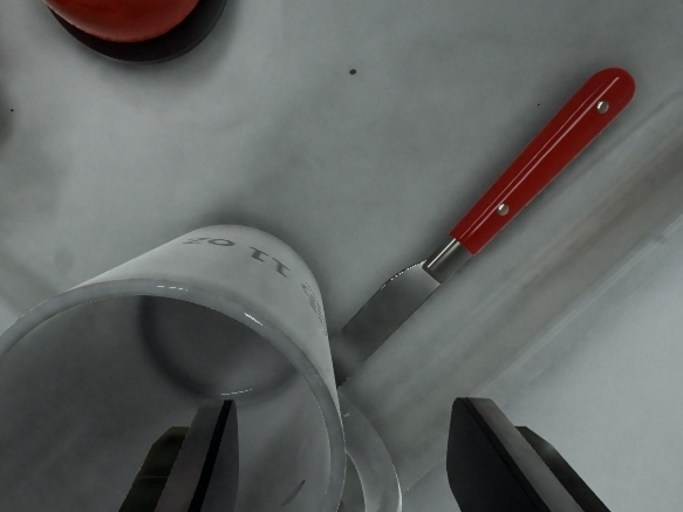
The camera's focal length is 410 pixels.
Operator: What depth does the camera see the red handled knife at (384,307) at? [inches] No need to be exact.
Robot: 7
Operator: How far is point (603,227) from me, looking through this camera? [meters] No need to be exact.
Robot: 0.18
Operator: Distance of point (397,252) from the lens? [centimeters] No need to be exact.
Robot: 18
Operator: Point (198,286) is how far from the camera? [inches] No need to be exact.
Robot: 3
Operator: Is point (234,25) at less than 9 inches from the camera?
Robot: Yes.
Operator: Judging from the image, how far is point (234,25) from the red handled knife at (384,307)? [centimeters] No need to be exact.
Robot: 13
